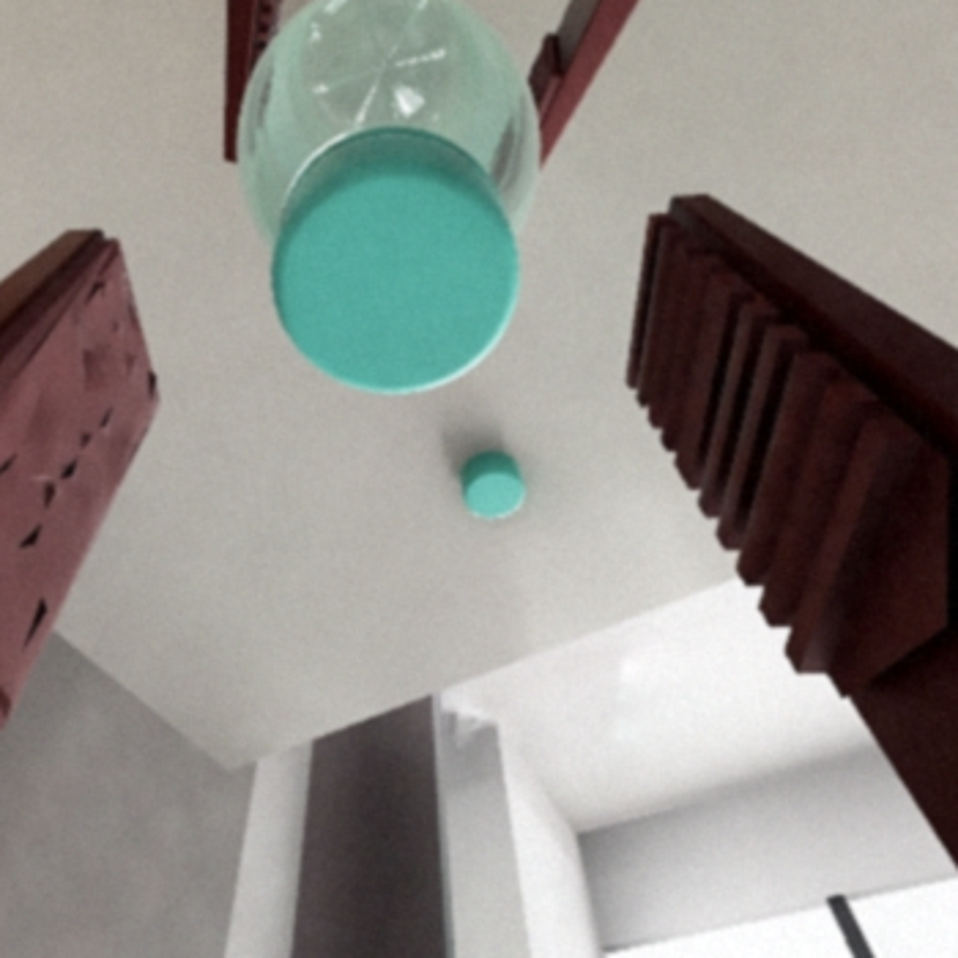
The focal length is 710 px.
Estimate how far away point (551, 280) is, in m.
0.33
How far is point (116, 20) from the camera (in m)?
0.27
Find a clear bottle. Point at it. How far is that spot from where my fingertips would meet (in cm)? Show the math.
Where the fingertips would meet: pixel (389, 309), depth ≈ 8.0 cm
Clear bottle: pixel (458, 72), depth ≈ 11.4 cm
Ahead = object depth - fingertip depth = 11.4 - 8.0 = 3.4 cm
Right of the fingertips ≈ 1.1 cm
Down from the fingertips ≈ -4.2 cm
Total distance = sqrt(ahead^2 + right^2 + down^2) = sqrt(3.4^2 + 1.1^2 + (-4.2)^2) = 5.5 cm
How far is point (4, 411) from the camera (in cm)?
5.1
